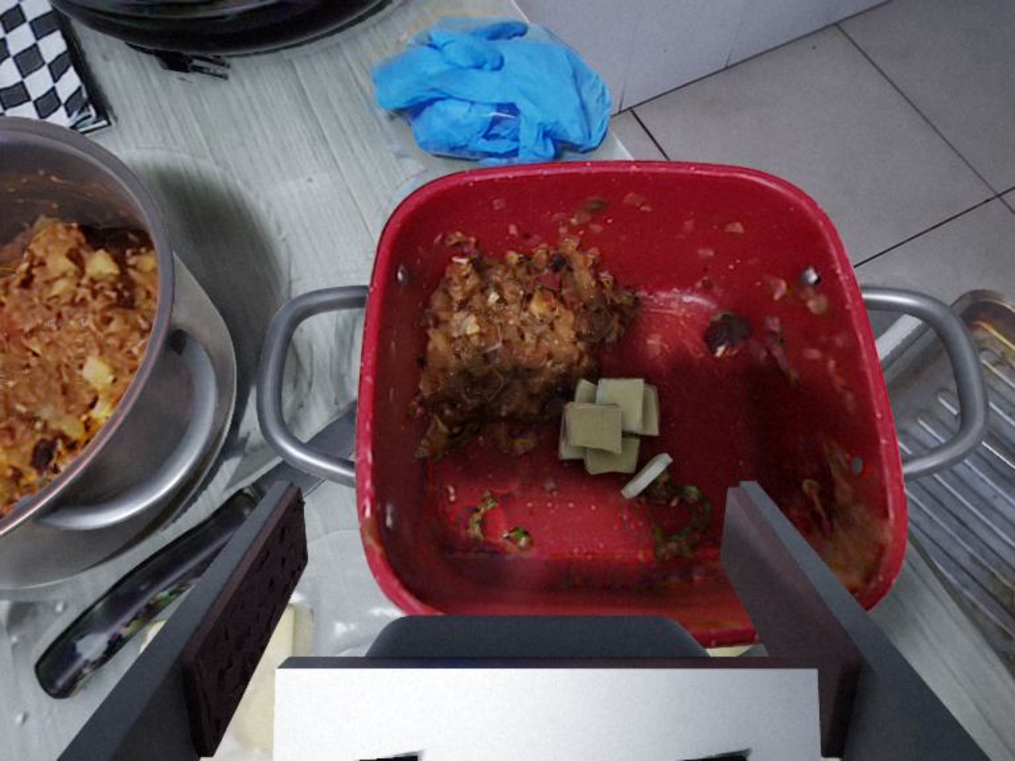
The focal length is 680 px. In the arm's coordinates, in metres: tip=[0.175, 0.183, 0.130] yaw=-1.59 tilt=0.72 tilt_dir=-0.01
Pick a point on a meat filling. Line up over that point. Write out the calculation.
Meat filling: at (469, 297)
Where the gripper would land: (512, 600)
Error right in the image ≈ -0.026 m
Error up in the image ≈ 0.175 m
Image right, in the arm's axes = (cos(yaw), sin(yaw)) = (cos(-1.59), sin(-1.59)) = (-0.019, -1.000)
Image up, in the arm's axes = (-sin(yaw), cos(yaw)) = (1.000, -0.019)
Move = error right × image right + error up × image up = -0.026 × (-0.019, -1.000) + 0.175 × (1.000, -0.019) = (0.175, 0.023) m
Goal = tip + move = (0.175, 0.183) + (0.175, 0.023) = (0.350, 0.206) m
Length of the move = √(0.175² + 0.023²) = 0.177 m
Already lined up (within 0.02 m)? 0.177 ≥ 0.02, so no
